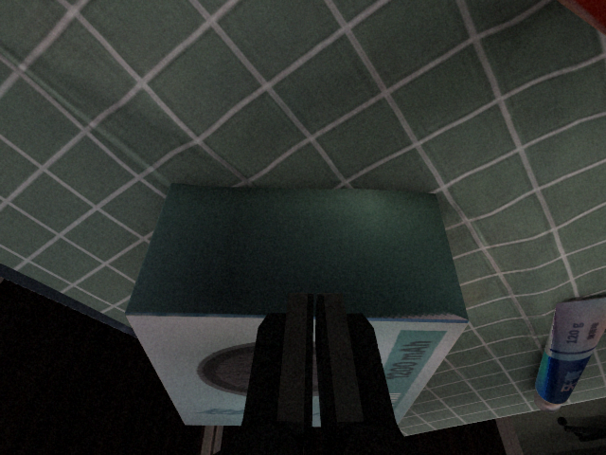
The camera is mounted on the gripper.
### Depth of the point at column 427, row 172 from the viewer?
It's about 24.0 cm away.

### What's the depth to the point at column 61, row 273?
About 31.4 cm from the camera.

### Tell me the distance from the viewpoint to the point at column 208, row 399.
26.0 cm.

